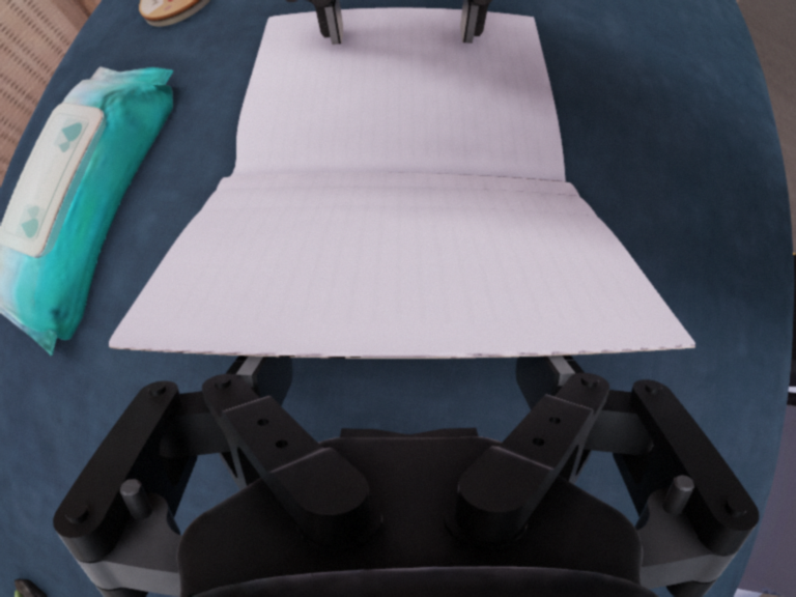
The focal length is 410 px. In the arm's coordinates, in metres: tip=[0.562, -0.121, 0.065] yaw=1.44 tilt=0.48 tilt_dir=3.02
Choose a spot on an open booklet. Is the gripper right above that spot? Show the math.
Open booklet: pixel (419, 256)
Where the gripper would land: (403, 352)
Gap right in the picture ≈ 0.005 m
Gap up in the picture ≈ 0.036 m
Picture right, in the arm's axes = (cos(yaw), sin(yaw)) = (cos(1.44), sin(1.44)) = (0.130, 0.991)
Picture up, in the arm's axes = (-sin(yaw), cos(yaw)) = (-0.991, 0.130)
Move = gap right × picture right + gap up × picture up = 0.005 × (0.130, 0.991) + 0.036 × (-0.991, 0.130) = (-0.035, 0.010) m
Goal = tip + move = (0.562, -0.121) + (-0.035, 0.010) = (0.527, -0.111) m
Distance to move = √((-0.035)² + 0.010²) = 0.036 m
Lined up (within 0.02 m)? 0.036 ≥ 0.02, so no
